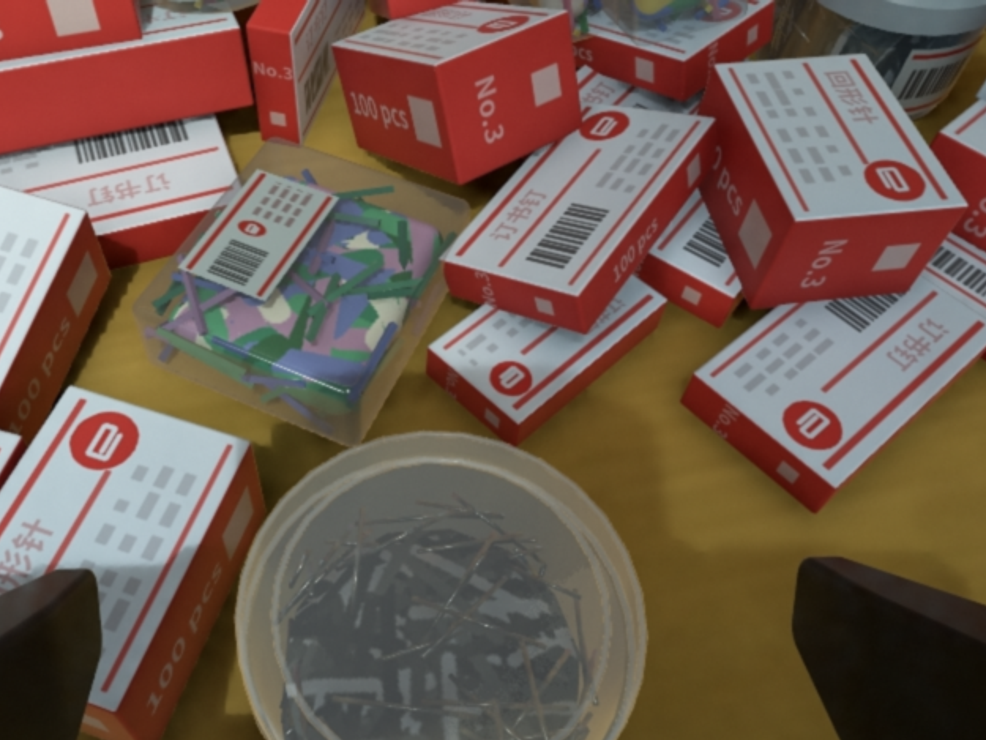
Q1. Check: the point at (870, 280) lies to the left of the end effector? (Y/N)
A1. N

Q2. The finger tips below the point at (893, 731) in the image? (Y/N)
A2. N

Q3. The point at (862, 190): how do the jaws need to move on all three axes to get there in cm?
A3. right: 9.5 cm; up: 4.0 cm; forward: 10.2 cm

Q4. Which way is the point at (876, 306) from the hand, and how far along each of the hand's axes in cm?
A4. right: 10.7 cm; up: 1.3 cm; forward: 11.3 cm

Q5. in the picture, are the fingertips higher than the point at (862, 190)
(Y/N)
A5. N

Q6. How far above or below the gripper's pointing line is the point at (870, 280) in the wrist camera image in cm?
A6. up: 2.0 cm

